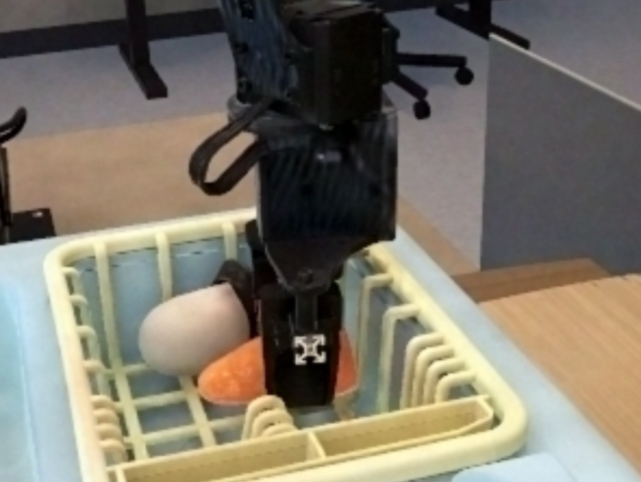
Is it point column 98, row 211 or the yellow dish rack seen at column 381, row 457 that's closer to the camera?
Closer: the yellow dish rack seen at column 381, row 457
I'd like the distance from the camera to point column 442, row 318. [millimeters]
It's about 367 millimeters away.
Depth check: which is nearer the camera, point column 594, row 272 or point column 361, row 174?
point column 361, row 174
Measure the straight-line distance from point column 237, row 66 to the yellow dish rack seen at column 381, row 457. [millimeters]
Roughly 131 millimeters.
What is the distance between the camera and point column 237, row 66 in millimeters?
Point column 237, row 66 sits about 337 millimeters away.
